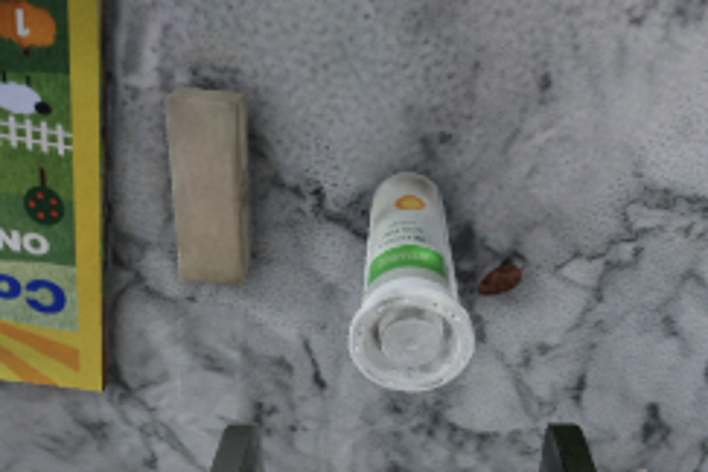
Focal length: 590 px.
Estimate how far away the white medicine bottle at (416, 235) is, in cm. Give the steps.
Physical size: about 2.7 cm
Edges: (367, 239), (448, 234)
Apparent size = sqrt((448 - 367)^2 + (239 - 234)^2) = 81 px
Depth = focal length * physical size / apparent size = 590 * 2.7 / 81 = 19.7 cm
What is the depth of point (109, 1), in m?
0.201
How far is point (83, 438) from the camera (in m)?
0.296
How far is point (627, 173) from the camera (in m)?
0.230
